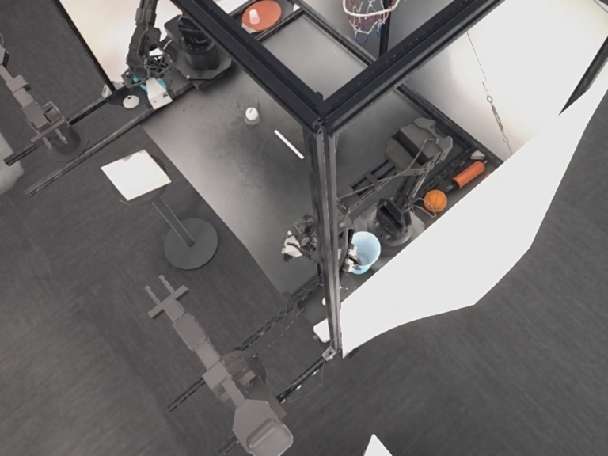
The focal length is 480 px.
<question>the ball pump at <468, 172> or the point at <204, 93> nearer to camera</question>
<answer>ball pump at <468, 172></answer>
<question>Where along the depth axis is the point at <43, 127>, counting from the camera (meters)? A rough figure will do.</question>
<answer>1.3</answer>
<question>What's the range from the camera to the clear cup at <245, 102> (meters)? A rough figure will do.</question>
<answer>1.6</answer>
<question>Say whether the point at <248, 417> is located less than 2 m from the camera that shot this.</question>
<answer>yes</answer>
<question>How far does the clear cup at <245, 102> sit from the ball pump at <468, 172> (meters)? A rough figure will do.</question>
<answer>0.8</answer>
